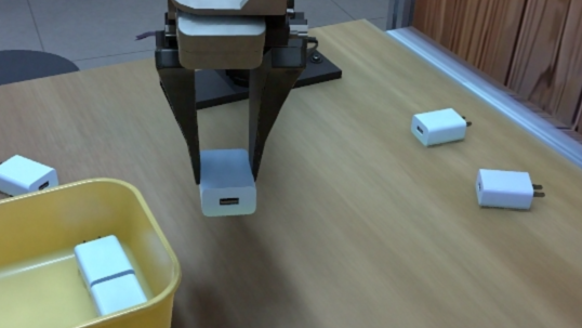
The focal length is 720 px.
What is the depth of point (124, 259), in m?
0.582
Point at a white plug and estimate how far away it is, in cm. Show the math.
Pixel: (92, 254)
Edge pixels: (80, 272), (123, 250)
Span in pixels = sqrt((123 - 80)^2 + (272 - 250)^2) = 48 px
True span ≈ 3.8 cm
Depth = focal length * true span / span in pixels = 720 * 3.8 / 48 = 57.0 cm
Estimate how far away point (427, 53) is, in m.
1.041
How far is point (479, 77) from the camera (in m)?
0.986
